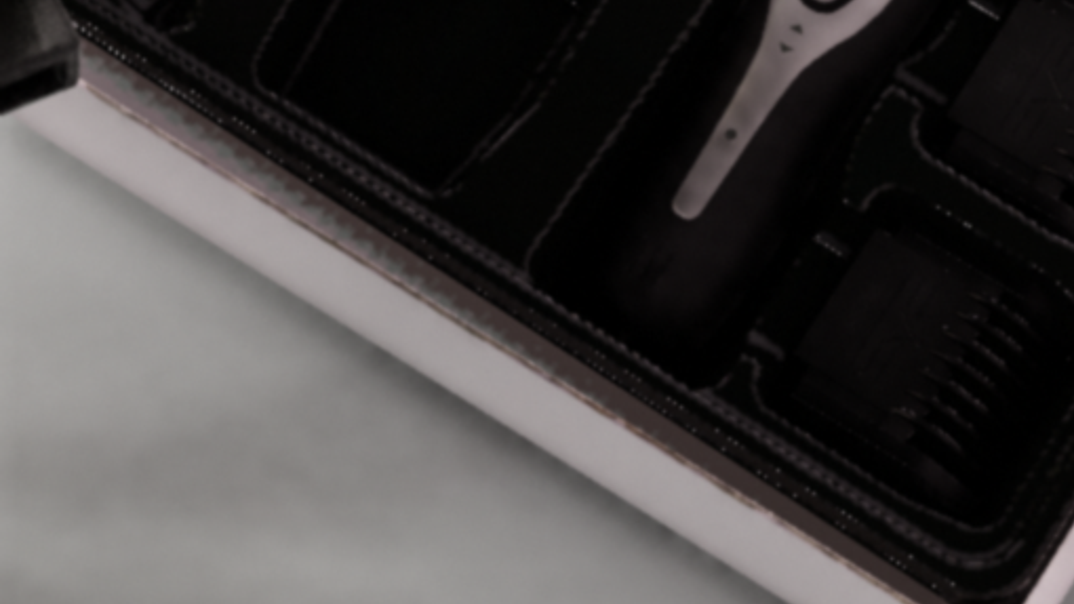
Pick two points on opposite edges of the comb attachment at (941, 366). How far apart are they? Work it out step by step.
Actual size ≈ 4.9 cm
Opposite edges: (829, 296), (1035, 425)
Size in the image = √((1035 − 829)² + (425 − 296)²) = 243 px
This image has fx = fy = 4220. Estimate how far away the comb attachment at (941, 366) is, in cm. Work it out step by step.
Depth = focal length × actual size ÷ size in the image = 4220 × 4.9 ÷ 243 = 85.1 cm
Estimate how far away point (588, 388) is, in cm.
84.3
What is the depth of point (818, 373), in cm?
83.7
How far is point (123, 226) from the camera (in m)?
0.880
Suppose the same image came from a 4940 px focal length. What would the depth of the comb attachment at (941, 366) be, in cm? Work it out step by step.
Depth = focal length × actual size ÷ size in the image = 4940 × 4.9 ÷ 243 = 99.6 cm
